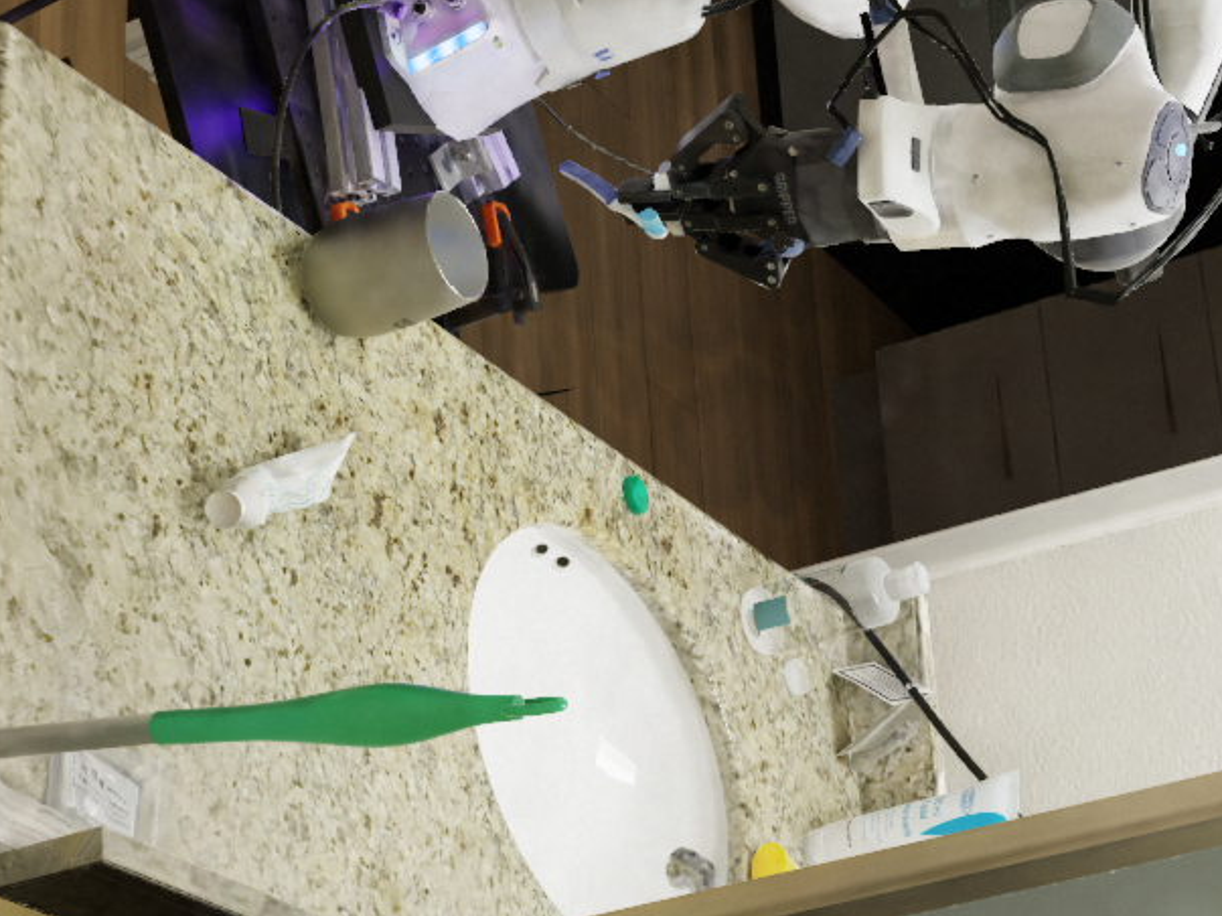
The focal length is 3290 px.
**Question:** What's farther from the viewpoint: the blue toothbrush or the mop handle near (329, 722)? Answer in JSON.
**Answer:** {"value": "blue toothbrush"}

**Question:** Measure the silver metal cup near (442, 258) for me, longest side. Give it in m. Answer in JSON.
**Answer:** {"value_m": 0.13}

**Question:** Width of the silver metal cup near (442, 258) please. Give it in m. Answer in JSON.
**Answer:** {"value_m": 0.08}

